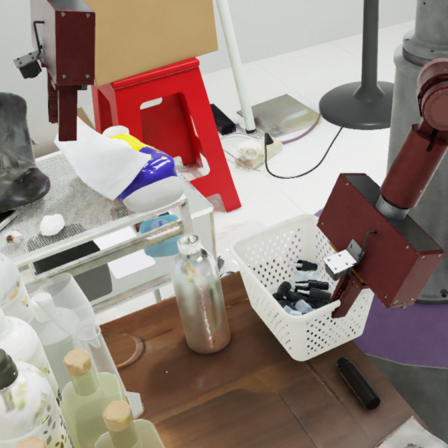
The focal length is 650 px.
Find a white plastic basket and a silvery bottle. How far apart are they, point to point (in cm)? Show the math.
White plastic basket: pixel (261, 293), depth ~ 90.6 cm
Silvery bottle: pixel (201, 295), depth ~ 91.3 cm
Offset across the image ~ 8.4 cm
Depth offset = 91.3 - 90.6 = 0.7 cm
Distance = sqrt(offset across the image**2 + depth offset**2) = sqrt(8.4**2 + 0.7**2) = 8.4 cm
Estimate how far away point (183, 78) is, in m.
1.759
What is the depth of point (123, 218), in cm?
100.6
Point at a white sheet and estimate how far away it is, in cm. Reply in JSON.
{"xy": [104, 165], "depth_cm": 98.3}
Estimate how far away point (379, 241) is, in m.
0.763
